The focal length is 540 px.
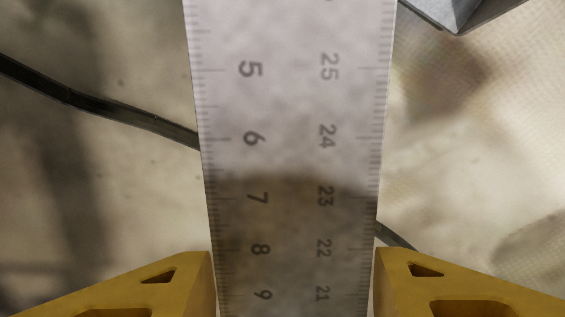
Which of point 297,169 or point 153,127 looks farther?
point 153,127

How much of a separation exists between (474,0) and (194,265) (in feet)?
0.455

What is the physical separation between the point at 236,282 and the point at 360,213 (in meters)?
0.024

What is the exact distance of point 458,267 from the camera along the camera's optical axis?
0.272ft

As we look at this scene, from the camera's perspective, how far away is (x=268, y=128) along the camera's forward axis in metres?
0.071

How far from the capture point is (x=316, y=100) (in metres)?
0.068

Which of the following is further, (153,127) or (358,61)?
(153,127)

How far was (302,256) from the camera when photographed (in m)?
0.084

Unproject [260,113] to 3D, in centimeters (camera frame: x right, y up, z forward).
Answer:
(-0.3, 0.6, 7.0)

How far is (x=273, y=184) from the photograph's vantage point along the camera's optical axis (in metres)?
0.076

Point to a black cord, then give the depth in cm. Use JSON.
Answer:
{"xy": [16, 74], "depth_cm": 17.6}

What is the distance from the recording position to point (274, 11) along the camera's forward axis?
0.062 m

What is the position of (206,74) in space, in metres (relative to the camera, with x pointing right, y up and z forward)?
(-0.009, 0.010, 0.067)

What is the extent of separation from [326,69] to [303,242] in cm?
2.9

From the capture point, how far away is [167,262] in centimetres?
8.8

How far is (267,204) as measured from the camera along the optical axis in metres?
0.078
